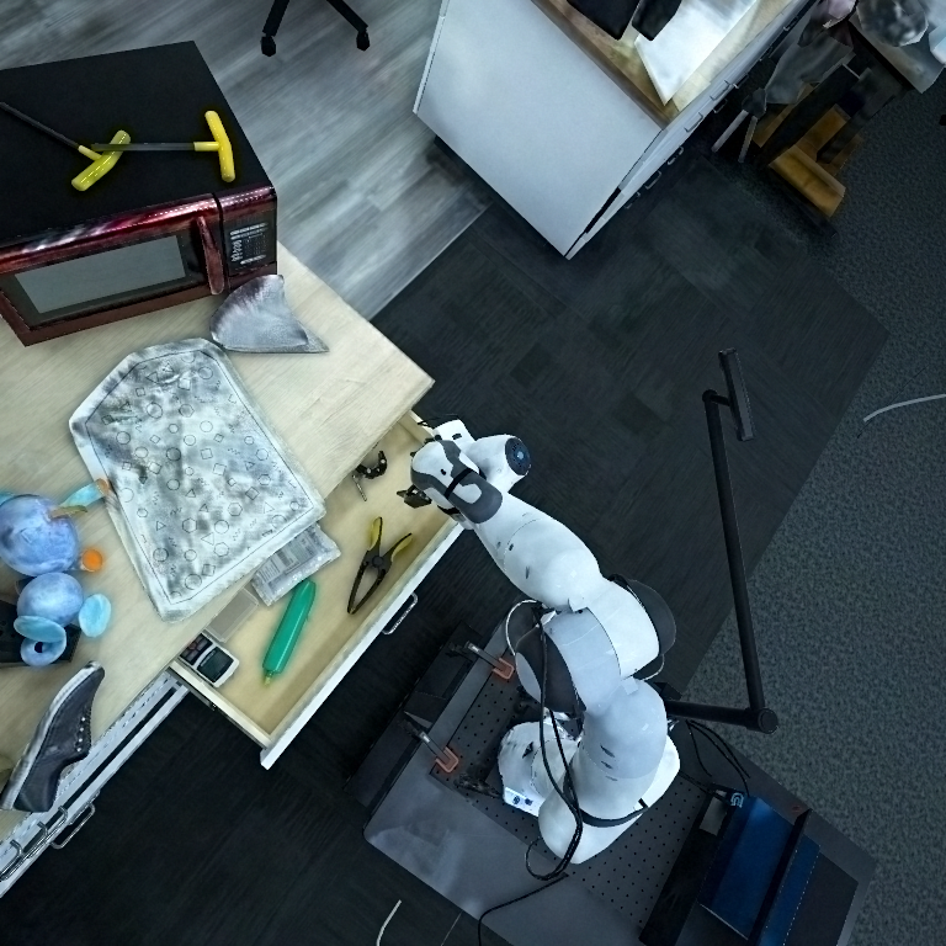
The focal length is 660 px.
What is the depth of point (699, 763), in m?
1.501
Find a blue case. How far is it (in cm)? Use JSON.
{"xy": [747, 872], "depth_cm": 129.9}
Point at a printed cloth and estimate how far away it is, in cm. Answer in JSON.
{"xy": [179, 456], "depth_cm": 125.8}
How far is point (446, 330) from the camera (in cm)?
246.8
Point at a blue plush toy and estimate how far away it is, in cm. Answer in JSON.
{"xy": [42, 545], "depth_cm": 104.5}
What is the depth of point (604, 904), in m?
1.368
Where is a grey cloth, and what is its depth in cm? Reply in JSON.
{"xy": [265, 306], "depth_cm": 134.3}
